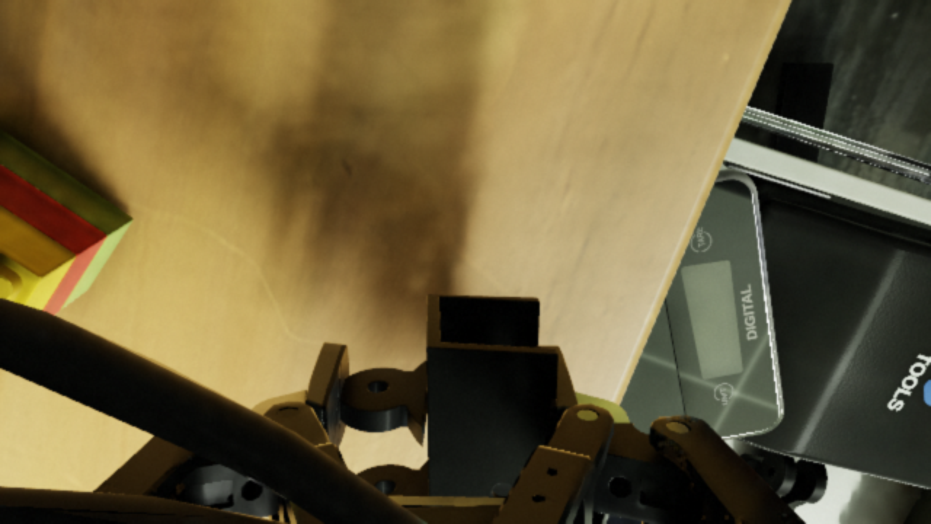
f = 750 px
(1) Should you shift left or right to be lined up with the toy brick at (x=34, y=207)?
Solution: The answer is left.
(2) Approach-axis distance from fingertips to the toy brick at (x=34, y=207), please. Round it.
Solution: Approximately 1 cm.
